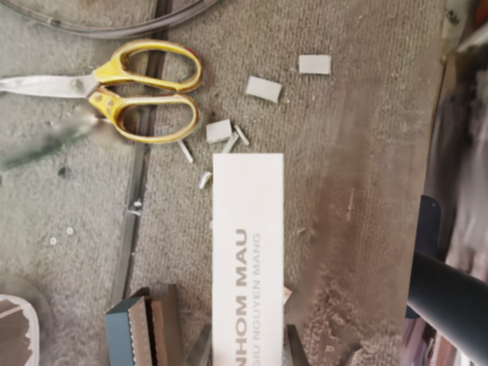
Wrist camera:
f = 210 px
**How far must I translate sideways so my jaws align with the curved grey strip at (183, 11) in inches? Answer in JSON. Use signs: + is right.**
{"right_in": -2.5}

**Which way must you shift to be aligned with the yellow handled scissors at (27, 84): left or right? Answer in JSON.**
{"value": "left"}

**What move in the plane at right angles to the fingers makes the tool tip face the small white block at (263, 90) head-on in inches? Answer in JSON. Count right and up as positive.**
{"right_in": 0.3, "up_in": 6.7}

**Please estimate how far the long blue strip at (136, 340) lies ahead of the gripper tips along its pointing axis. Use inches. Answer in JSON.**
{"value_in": 1.6}

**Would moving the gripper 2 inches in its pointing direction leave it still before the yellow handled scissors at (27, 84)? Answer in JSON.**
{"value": true}

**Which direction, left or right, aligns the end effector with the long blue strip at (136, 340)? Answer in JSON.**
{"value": "left"}

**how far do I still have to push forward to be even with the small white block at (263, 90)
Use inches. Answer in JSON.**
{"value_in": 3.1}

